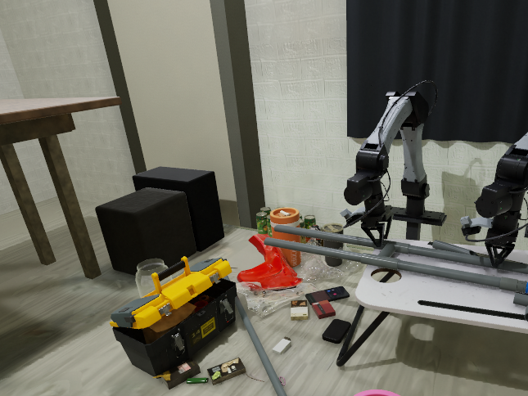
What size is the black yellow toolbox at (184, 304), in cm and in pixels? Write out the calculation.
True span: about 38.9 cm
Edge pixels: (125, 352), (230, 268)
Span in the image = sqrt((230 - 125)^2 + (352 - 268)^2) = 134 px
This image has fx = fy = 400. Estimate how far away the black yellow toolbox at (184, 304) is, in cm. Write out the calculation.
Distance from the camera = focal length * true span / span in the image = 400 * 38.9 / 134 = 116.1 cm
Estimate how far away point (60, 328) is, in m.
1.407
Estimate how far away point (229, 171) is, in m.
2.017
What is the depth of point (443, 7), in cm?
129.1
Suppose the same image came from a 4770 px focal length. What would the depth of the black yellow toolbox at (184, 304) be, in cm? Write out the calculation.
Distance from the camera = focal length * true span / span in the image = 4770 * 38.9 / 134 = 1384.7 cm
